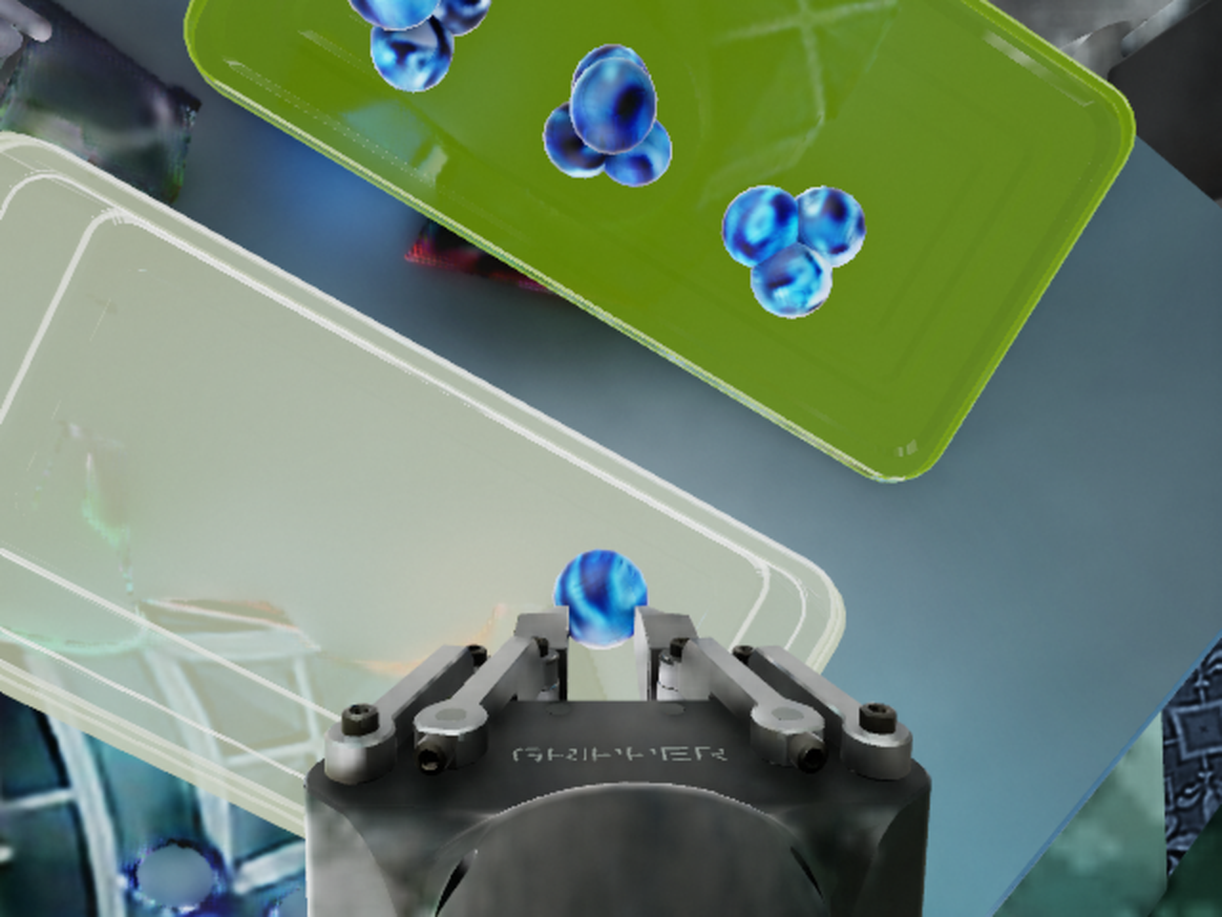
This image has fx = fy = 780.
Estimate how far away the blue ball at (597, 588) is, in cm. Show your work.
True size: about 2.8 cm
Opposite edges: (580, 554), (624, 641)
Apparent size = sqrt((624 - 580)^2 + (641 - 554)^2) = 97 px
Distance from the camera = focal length * true size / apparent size = 780 * 2.8 / 97 = 22.5 cm
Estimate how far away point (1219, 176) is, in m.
0.563
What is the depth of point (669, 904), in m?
0.069
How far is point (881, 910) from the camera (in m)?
0.106
